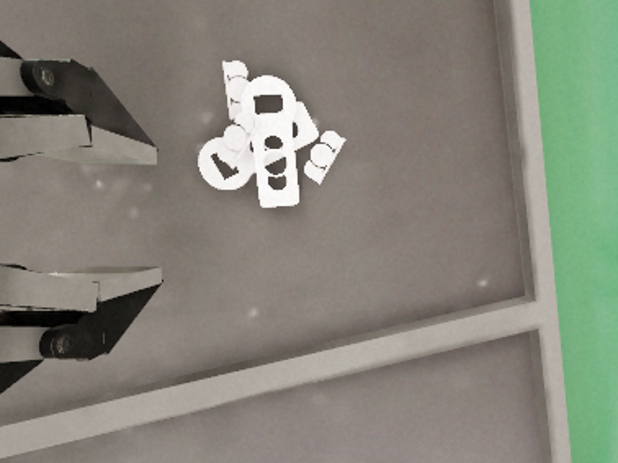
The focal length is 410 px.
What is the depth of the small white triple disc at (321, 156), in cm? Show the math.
Physical size ≈ 2.5 cm
Endpoints: (309, 178), (335, 133)
Size in the image = sqrt((335 - 309)^2 + (178 - 133)^2) = 52 px
Distance from the camera = focal length * physical size / size in the image = 410 * 2.5 / 52 = 19.7 cm
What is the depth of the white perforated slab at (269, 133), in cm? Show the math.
Physical size ≈ 5.7 cm
Endpoints: (267, 77), (272, 205)
Size in the image = sqrt((272 - 267)^2 + (205 - 77)^2) = 128 px
Distance from the camera = focal length * physical size / size in the image = 410 * 5.7 / 128 = 18.3 cm
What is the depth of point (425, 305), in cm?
22.8
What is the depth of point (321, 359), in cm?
21.4
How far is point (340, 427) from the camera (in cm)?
23.5
